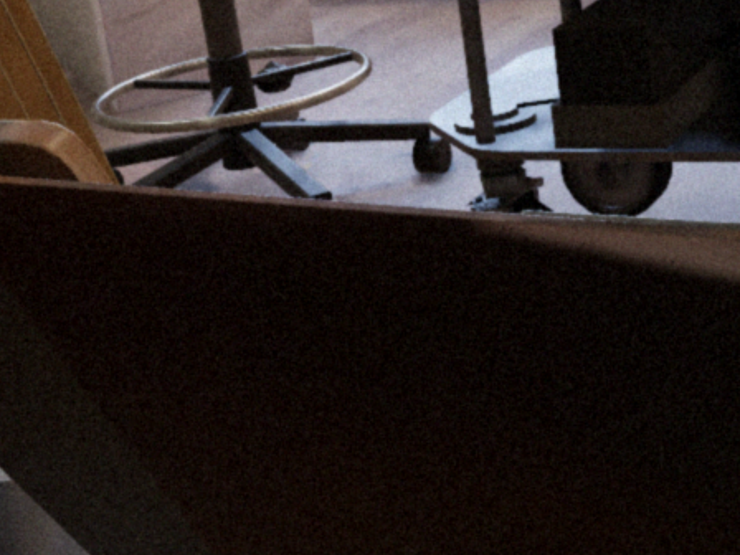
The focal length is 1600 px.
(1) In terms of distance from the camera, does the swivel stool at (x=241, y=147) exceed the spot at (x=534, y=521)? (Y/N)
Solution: Y.
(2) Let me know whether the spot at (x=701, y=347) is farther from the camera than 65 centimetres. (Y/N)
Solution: N.
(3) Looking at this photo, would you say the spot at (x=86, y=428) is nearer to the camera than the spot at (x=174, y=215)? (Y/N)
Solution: N.
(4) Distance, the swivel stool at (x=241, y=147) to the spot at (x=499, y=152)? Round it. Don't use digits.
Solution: Seventy-one centimetres.
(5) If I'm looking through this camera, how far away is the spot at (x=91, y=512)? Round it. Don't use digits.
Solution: Eighty-three centimetres.
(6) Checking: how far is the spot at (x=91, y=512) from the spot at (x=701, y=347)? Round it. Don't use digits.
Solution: Forty-six centimetres.
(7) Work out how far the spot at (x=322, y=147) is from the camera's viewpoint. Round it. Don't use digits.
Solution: Two hundred fifty-five centimetres.
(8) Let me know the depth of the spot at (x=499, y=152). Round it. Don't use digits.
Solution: One hundred fifty-nine centimetres.
